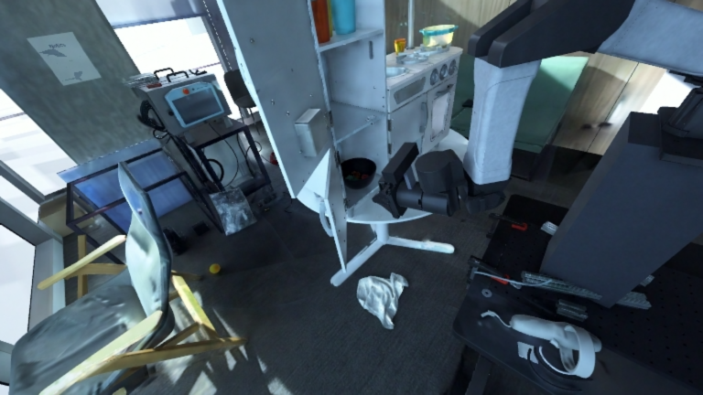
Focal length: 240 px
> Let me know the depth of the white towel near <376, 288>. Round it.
58 inches.
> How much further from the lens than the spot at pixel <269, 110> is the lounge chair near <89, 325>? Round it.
25 inches.
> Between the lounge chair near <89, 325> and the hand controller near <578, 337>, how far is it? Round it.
69 inches.
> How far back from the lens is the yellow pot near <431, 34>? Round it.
39 inches.
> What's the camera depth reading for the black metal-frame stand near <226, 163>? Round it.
84 inches.
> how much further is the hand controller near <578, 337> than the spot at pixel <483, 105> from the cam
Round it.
5 inches.
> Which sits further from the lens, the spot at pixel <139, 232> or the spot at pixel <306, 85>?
The spot at pixel <139, 232>.
